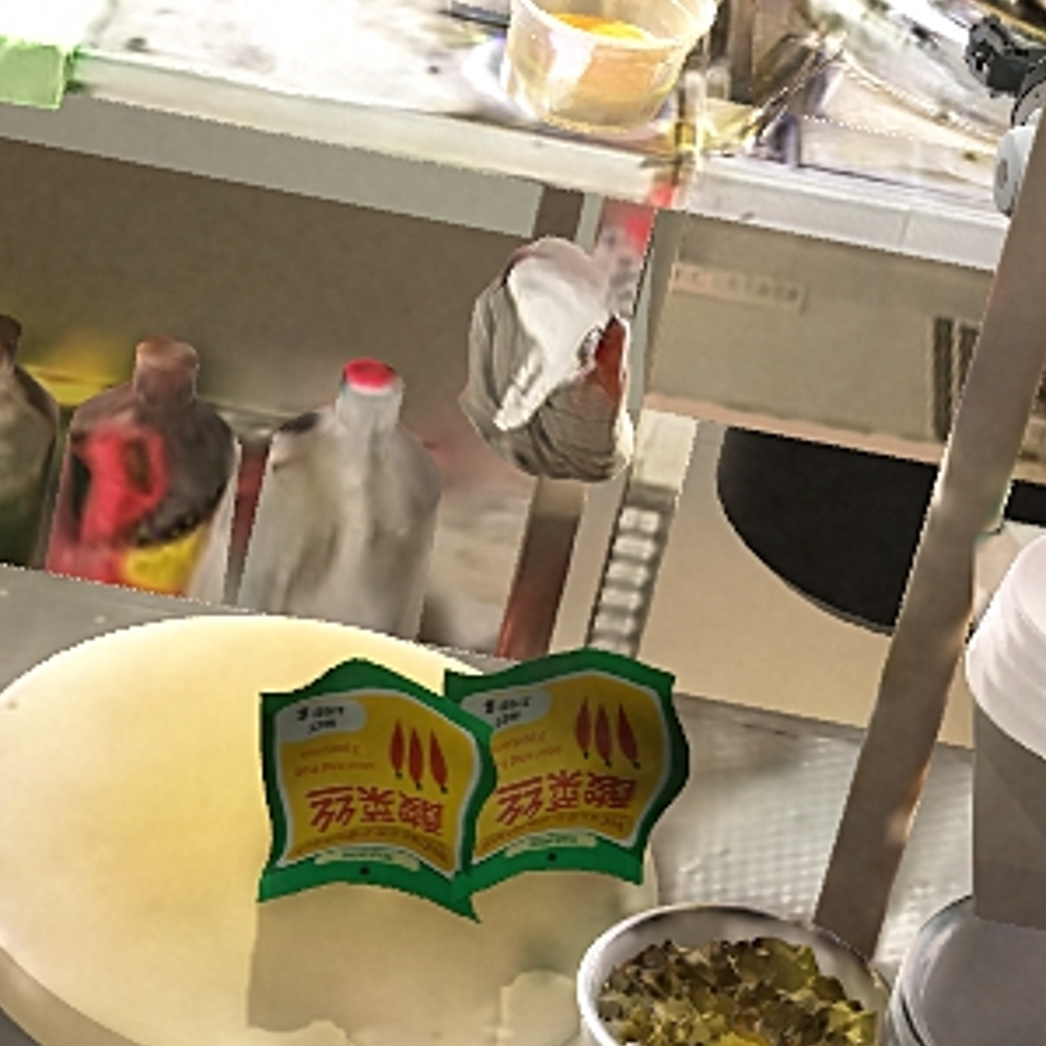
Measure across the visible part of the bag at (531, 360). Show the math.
Real span ≈ 11.6 cm
Opposite edges: (468, 360), (628, 360)
Span in the image = 628 - 468 = 160 px
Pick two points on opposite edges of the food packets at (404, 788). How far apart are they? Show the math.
Real span ≈ 11.8 cm
Opposite edges: (262, 775), (488, 797)
Span in the image = sqrt((488 - 262)^2 + (797 - 775)^2) = 227 px
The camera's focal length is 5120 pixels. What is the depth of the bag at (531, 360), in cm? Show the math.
Distance from the camera = focal length * real span / span in the image = 5120 * 11.6 / 160 = 371.2 cm
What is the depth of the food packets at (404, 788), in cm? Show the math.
Distance from the camera = focal length * real span / span in the image = 5120 * 11.8 / 227 = 266.1 cm
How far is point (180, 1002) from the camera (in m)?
2.591
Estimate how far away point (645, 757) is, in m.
2.745
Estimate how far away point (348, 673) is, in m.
2.649
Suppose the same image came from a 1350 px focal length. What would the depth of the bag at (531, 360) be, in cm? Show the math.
Distance from the camera = focal length * real span / span in the image = 1350 * 11.6 / 160 = 97.9 cm
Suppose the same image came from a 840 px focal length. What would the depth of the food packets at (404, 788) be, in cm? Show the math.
Distance from the camera = focal length * real span / span in the image = 840 * 11.8 / 227 = 43.7 cm
